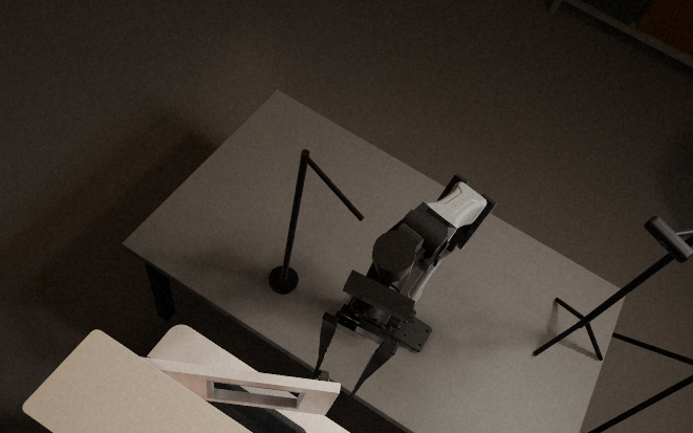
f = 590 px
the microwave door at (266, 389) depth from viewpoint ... 0.78 meters.
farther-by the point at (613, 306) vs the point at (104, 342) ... 0.77 meters.
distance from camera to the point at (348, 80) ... 2.40 meters.
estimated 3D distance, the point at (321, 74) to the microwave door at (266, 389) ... 1.80 meters.
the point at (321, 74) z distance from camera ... 2.39 meters.
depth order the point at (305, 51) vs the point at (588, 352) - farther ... The point at (305, 51).
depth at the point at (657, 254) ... 2.19 meters.
